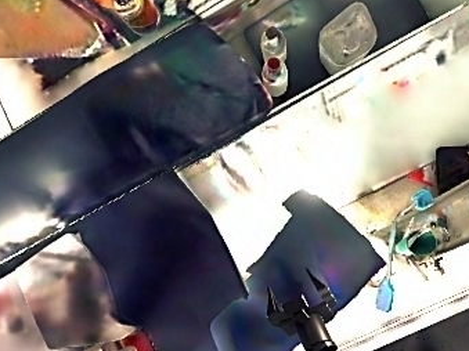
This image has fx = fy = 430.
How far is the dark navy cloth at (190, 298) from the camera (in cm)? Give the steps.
Real size ≈ 29.2 cm
Opposite edges: (138, 326), (240, 272)
Size in the image = √((240 - 138)² + (326 - 272)²) = 115 px
Distance from the camera = focal length × real size / size in the image = 430 × 29.2 / 115 = 109.2 cm
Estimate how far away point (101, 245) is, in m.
1.117
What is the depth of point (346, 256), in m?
0.979
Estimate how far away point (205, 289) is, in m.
1.048
